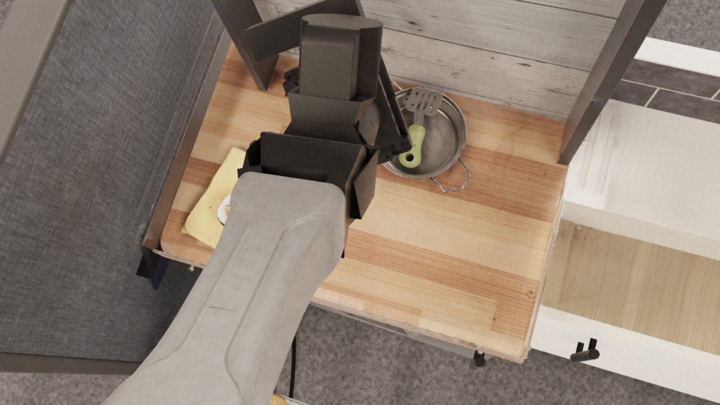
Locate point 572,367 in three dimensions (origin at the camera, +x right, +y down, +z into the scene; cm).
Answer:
(37.3, 28.8, 123.4)

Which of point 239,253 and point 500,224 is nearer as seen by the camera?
point 239,253

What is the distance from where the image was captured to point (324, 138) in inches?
18.79

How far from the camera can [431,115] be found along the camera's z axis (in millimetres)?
713

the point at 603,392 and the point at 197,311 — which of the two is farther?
the point at 603,392

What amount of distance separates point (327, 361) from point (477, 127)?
0.687 meters

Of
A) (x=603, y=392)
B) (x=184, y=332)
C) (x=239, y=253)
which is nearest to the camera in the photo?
(x=184, y=332)

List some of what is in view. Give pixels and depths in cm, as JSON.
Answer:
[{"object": "white panel", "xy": [586, 341], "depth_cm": 89.5}]

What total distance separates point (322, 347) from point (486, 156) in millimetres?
677

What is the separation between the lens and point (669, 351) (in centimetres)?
76.7

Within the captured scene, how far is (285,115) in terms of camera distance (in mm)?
762

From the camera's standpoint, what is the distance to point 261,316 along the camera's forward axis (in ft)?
1.073

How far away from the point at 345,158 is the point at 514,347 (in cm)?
33.0

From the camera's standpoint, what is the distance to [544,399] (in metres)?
1.225

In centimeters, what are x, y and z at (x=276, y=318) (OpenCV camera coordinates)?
(-4.0, 5.5, 33.4)

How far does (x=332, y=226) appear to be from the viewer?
39.9 cm

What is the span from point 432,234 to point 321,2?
27.6 cm

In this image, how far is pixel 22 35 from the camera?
54.7 cm
